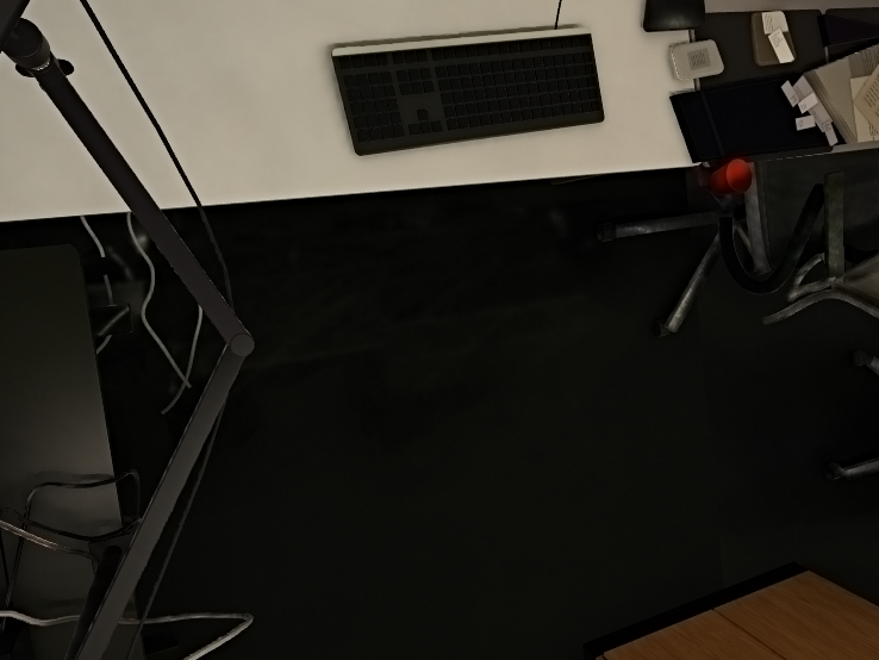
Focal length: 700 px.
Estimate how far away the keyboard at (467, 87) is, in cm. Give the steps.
Real size ≈ 16.7 cm
Edge pixels: (461, 37), (475, 140)
Size in pixels = sqrt((475 - 461)^2 + (140 - 37)^2) = 104 px
Depth = focal length * real size / size in pixels = 700 * 16.7 / 104 = 112.4 cm
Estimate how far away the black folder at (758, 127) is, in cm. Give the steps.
Real size ≈ 14.4 cm
Edge pixels: (752, 81), (762, 154)
Size in pixels = sqrt((762 - 752)^2 + (154 - 81)^2) = 74 px
Depth = focal length * real size / size in pixels = 700 * 14.4 / 74 = 136.2 cm
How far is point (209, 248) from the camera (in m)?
1.82
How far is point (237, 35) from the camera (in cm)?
103.9
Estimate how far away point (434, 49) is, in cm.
111.7
